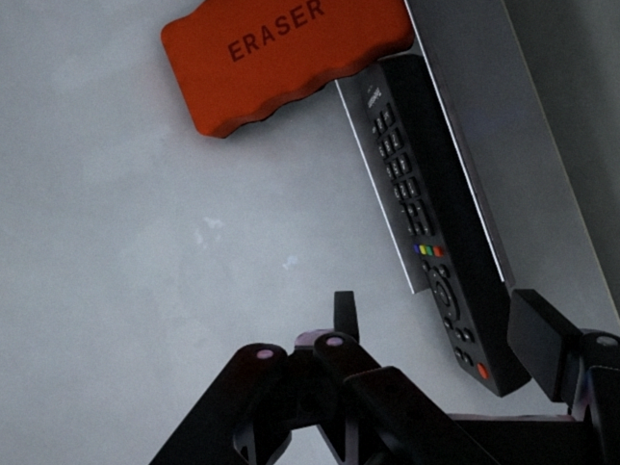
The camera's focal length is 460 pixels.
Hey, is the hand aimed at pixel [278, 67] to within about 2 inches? Nope.
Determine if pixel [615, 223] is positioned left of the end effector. Nope.
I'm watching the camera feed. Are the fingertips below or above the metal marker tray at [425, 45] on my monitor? Below.
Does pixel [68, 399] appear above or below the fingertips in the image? Below.
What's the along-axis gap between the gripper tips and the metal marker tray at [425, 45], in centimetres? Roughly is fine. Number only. 5
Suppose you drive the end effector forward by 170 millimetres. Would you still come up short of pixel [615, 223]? Nope.
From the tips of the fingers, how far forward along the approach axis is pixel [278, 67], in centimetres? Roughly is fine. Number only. 7
